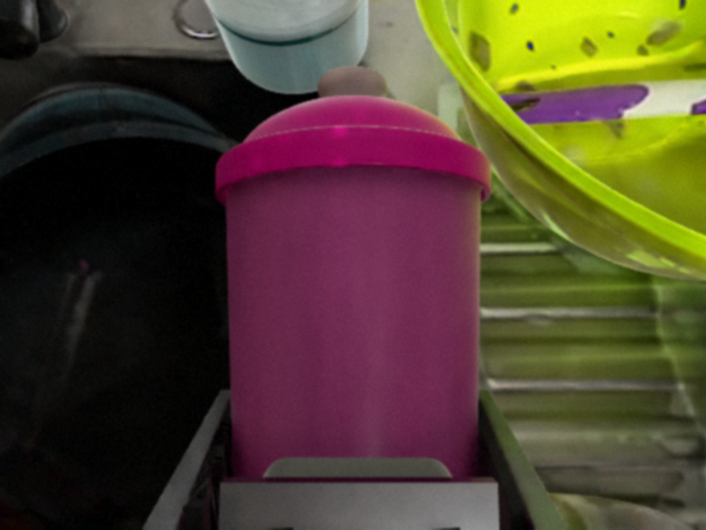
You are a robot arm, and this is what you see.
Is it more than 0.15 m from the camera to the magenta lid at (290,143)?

Nope

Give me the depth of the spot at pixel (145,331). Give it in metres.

About 0.315 m

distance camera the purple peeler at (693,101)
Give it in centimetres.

About 24.7 cm

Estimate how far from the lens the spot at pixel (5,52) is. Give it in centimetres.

About 28.0 cm

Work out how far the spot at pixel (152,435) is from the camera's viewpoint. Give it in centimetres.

About 29.1 cm

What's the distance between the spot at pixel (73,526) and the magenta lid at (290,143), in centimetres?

About 22.2 cm

